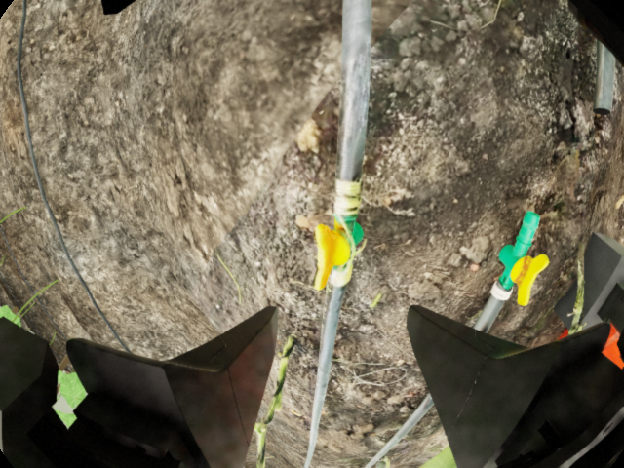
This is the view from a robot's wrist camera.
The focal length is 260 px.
Seen from the camera, the surface at 401,61 lies at a depth of 16.2 cm.
Seen from the camera, the grey pipe at 482,325 lies at a depth of 22.5 cm.
Seen from the camera, the surface at 515,175 lies at a depth of 18.6 cm.
Seen from the camera, the surface at 260,282 lies at a depth of 39.6 cm.
Seen from the camera, the surface at 355,103 lies at a depth of 13.9 cm.
Seen from the camera, the surface at 267,180 lies at a depth of 26.4 cm.
The camera sees the surface at 472,99 at a depth of 16.4 cm.
